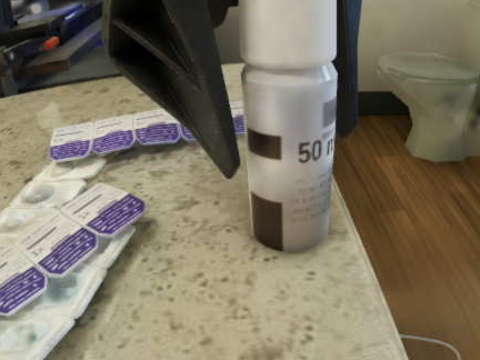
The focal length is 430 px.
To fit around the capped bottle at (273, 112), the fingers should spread 35 millimeters.
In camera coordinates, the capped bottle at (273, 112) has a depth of 152 millimeters.
